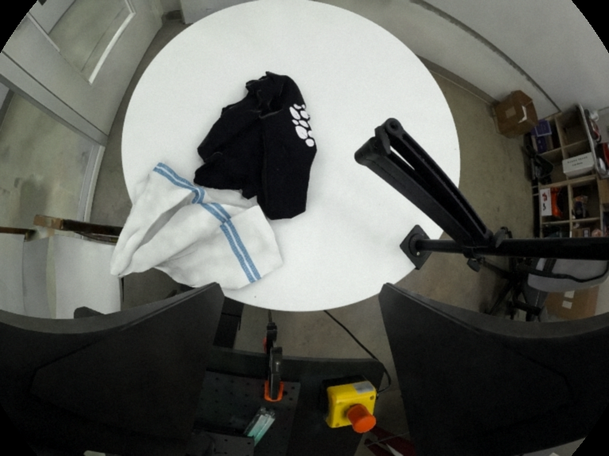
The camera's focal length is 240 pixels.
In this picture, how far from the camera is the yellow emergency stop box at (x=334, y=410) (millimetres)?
Approximately 308 mm
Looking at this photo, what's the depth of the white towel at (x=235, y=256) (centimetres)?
Approximately 44.6 cm
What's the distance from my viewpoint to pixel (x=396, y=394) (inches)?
Approximately 49.5 in
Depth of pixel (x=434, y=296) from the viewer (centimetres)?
Approximately 133.0 cm
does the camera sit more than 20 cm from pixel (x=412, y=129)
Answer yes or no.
Yes
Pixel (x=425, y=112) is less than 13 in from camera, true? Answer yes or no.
No
